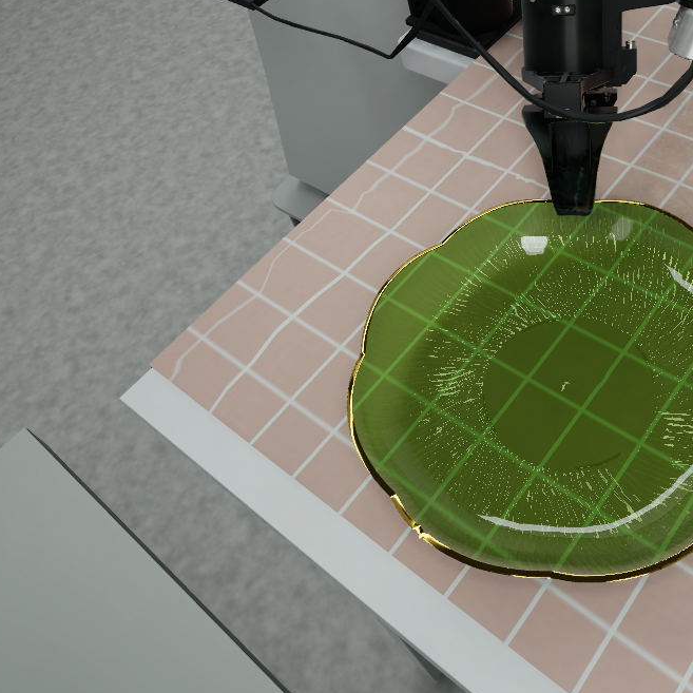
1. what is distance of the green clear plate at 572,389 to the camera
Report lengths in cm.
46.7 centimeters.
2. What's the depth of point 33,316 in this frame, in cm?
174.8 centimeters.
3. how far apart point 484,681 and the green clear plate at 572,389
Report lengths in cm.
16.4 centimeters.
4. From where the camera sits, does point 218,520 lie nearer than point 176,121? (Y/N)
Y.
